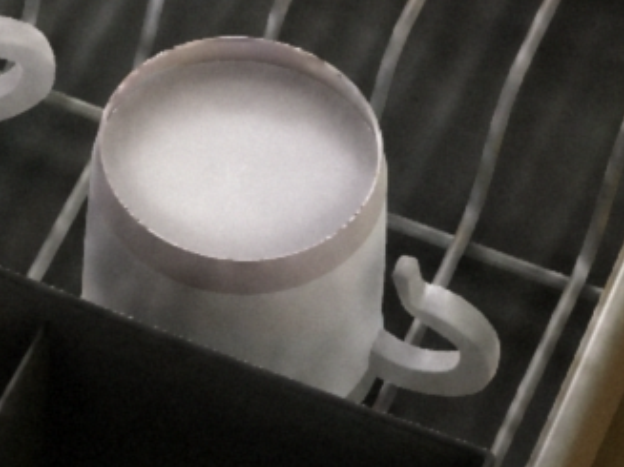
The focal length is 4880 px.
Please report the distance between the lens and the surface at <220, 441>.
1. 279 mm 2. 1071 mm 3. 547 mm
2. 1071 mm
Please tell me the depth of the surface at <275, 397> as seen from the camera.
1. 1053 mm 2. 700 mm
1. 1053 mm
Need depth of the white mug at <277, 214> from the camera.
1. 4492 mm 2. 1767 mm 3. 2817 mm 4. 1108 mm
4. 1108 mm
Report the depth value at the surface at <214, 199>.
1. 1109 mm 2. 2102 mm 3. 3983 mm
1. 1109 mm
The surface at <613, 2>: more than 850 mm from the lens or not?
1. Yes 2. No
1. Yes
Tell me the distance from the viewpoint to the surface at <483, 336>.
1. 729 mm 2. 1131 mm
2. 1131 mm
